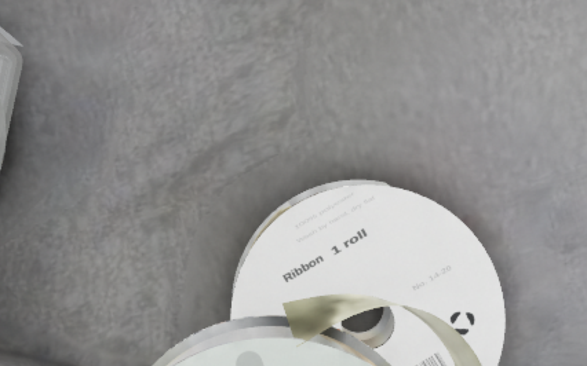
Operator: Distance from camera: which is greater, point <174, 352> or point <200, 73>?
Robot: point <200, 73>
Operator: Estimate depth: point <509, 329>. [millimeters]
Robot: 295 millimetres
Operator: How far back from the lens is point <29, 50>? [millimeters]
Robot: 276 millimetres
